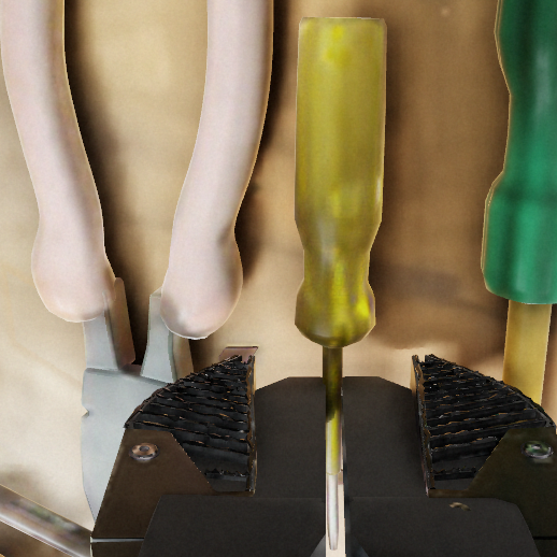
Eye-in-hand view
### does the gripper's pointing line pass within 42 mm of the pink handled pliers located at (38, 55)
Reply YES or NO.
NO.

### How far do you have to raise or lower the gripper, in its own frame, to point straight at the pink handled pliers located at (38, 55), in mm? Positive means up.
77

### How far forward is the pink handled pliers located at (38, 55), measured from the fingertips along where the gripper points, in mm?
17

